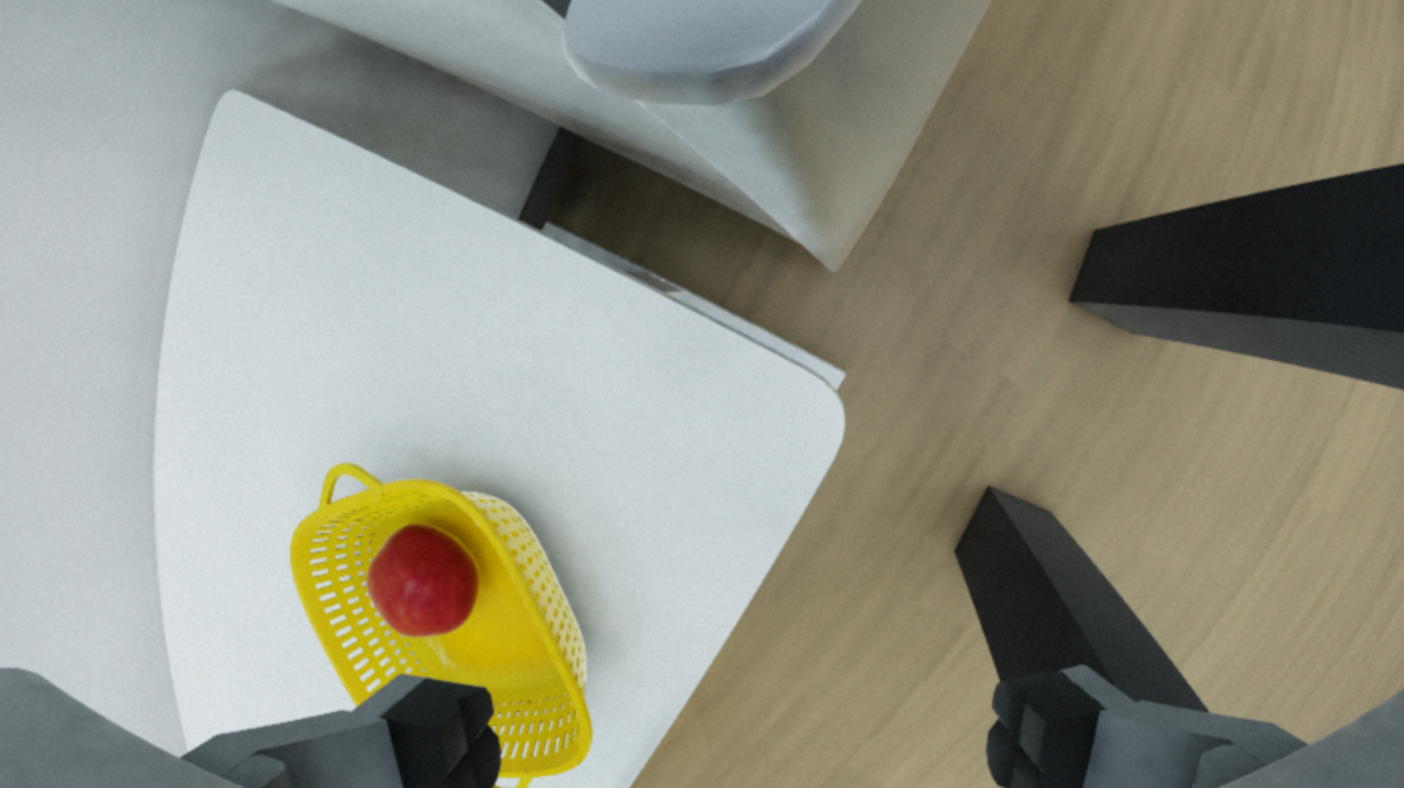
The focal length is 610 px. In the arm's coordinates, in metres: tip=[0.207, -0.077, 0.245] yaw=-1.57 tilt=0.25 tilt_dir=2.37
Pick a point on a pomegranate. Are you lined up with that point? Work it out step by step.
Pomegranate: pixel (420, 568)
Where the gripper would land: (821, 416)
Gap right in the picture ≈ -0.223 m
Gap up in the picture ≈ -0.084 m
Picture right, in the arm's axes = (cos(yaw), sin(yaw)) = (cos(-1.57), sin(-1.57)) = (0.001, -1.000)
Picture up, in the arm's axes = (-sin(yaw), cos(yaw)) = (1.000, 0.001)
Move = gap right · picture right + gap up · picture up = -0.223 · (0.001, -1.000) + (-0.084) · (1.000, 0.001) = (-0.084, 0.223) m
New position = tip + move = (0.207, -0.077) + (-0.084, 0.223) = (0.123, 0.146) m
Distance to move = √((-0.084)² + 0.223²) = 0.238 m
Lined up (within 0.02 m)? 0.238 ≥ 0.02, so no
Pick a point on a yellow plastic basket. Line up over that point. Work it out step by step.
Yellow plastic basket: pixel (518, 635)
Where the gripper would land: (821, 416)
Gap right in the picture ≈ -0.199 m
Gap up in the picture ≈ -0.158 m
Picture right, in the arm's axes = (cos(yaw), sin(yaw)) = (cos(-1.57), sin(-1.57)) = (0.001, -1.000)
Picture up, in the arm's axes = (-sin(yaw), cos(yaw)) = (1.000, 0.001)
Move = gap right · picture right + gap up · picture up = -0.199 · (0.001, -1.000) + (-0.158) · (1.000, 0.001) = (-0.158, 0.199) m
New position = tip + move = (0.207, -0.077) + (-0.158, 0.199) = (0.049, 0.122) m
Distance to move = √((-0.158)² + 0.199²) = 0.254 m
Already lined up (within 0.02 m)? 0.254 ≥ 0.02, so no
